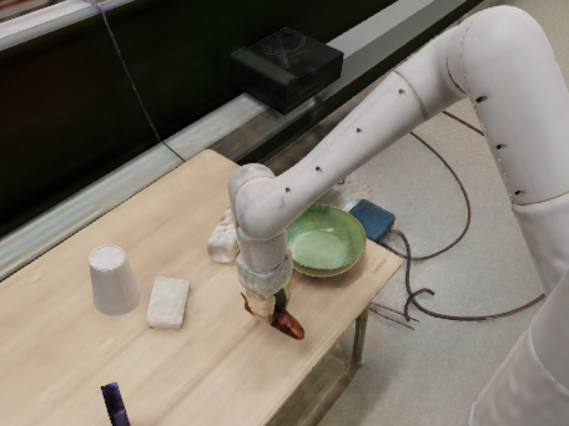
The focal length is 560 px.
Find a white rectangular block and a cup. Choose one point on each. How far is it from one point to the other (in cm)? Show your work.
White rectangular block: pixel (162, 310), depth ≈ 109.1 cm
Cup: pixel (119, 290), depth ≈ 105.5 cm
Offset across the image ≈ 8.1 cm
Depth offset = 109.1 − 105.5 = 3.6 cm
Straight-line distance = √(offset across the image² + depth offset²) = √(8.1² + 3.6²) = 8.9 cm
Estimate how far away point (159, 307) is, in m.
1.096
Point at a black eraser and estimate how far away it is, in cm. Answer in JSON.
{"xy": [116, 421], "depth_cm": 83.5}
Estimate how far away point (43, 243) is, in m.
1.229
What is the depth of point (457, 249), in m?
1.985
